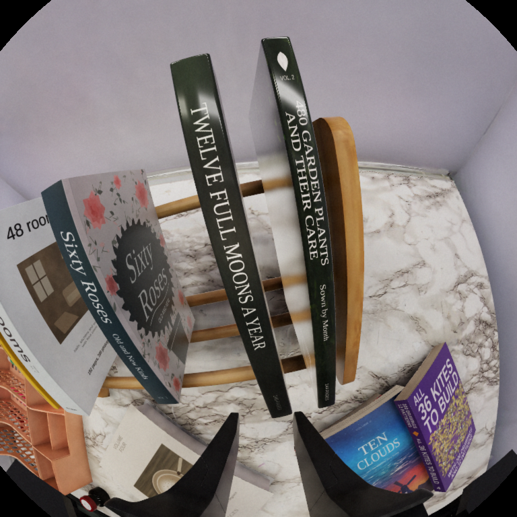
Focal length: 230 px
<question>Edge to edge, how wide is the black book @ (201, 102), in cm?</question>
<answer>around 1.6 centimetres</answer>
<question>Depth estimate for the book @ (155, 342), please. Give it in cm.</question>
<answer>around 16.6 centimetres</answer>
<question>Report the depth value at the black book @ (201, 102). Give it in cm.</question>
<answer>around 6.6 centimetres</answer>
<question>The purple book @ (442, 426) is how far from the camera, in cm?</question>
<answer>around 16.6 centimetres</answer>
